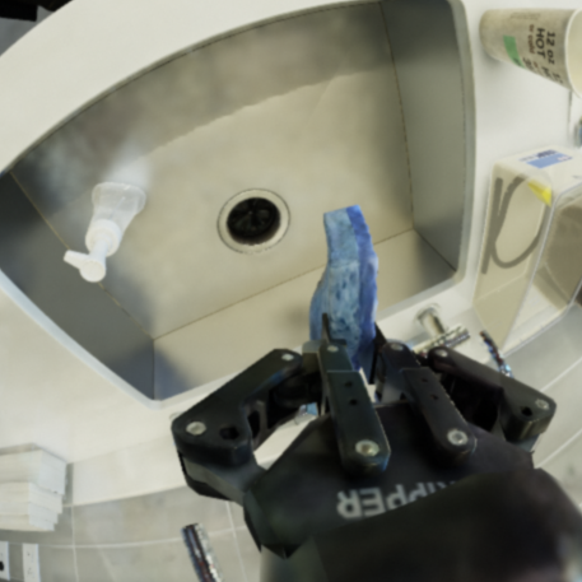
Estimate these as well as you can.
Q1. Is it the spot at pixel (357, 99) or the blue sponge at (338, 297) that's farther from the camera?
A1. My answer is the spot at pixel (357, 99).

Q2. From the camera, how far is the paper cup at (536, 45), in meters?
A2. Somewhere near 0.151m.

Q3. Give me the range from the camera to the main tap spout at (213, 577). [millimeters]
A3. Estimated at 210mm.

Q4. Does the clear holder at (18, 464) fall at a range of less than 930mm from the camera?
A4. yes

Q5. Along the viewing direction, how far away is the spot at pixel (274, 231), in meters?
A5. Roughly 0.527m.

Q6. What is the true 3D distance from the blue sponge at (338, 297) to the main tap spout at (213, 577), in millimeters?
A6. About 299mm.

